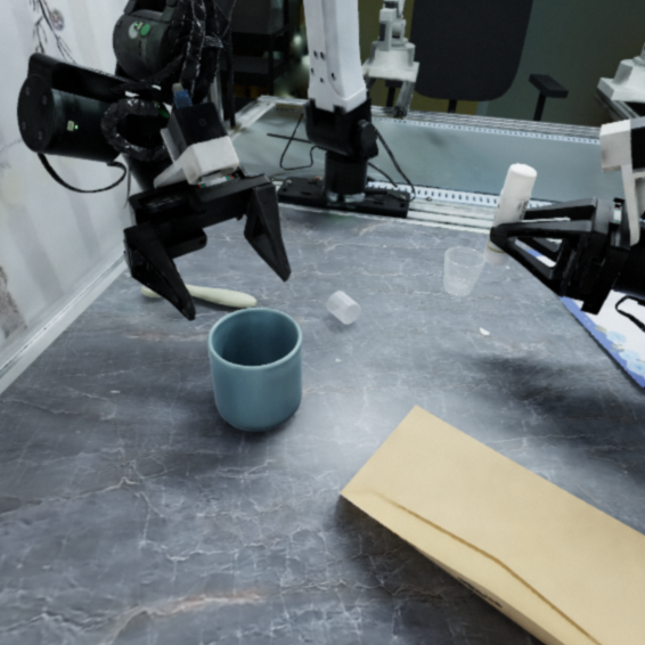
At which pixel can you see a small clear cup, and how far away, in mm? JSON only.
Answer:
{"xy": [462, 277], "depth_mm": 534}

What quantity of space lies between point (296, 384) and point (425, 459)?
0.12 metres

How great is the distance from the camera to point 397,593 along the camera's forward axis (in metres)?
0.31

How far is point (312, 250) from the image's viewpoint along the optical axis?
629mm

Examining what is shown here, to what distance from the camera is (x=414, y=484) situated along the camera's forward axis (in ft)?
1.19

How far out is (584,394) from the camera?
442mm

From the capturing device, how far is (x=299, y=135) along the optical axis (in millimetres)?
966

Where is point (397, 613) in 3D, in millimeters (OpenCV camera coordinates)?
(45, 177, 297)

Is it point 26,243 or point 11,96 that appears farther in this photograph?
point 26,243

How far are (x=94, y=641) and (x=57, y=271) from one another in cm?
45.2

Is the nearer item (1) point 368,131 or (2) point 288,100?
(1) point 368,131

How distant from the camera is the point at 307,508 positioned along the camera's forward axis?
13.71 inches

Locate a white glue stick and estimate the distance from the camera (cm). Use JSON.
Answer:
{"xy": [508, 211], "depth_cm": 41.7}

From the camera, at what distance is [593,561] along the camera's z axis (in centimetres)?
32.2

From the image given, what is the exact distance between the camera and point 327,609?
0.30m

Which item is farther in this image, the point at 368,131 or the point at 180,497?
the point at 368,131

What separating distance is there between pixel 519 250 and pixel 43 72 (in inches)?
15.97

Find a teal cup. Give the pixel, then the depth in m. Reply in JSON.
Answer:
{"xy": [253, 375], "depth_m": 0.355}

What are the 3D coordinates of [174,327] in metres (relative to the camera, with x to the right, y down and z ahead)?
(-0.152, 0.005, 0.499)

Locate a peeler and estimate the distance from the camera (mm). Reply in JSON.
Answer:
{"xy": [243, 299], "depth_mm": 521}

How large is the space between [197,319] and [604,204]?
40.1cm

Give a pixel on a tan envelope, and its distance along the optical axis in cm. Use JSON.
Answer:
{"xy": [593, 566], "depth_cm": 31.9}
